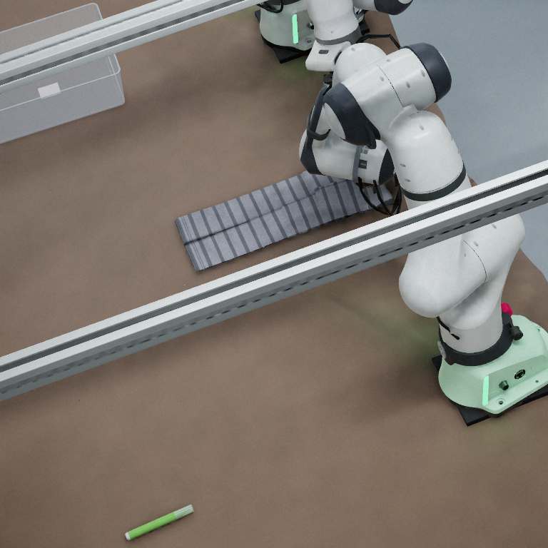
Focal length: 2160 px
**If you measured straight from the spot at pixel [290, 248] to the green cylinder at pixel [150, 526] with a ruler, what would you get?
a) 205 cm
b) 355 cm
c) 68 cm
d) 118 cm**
c) 68 cm

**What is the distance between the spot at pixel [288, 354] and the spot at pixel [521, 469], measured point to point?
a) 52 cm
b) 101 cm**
a) 52 cm

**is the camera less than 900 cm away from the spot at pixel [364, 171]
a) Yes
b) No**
a) Yes

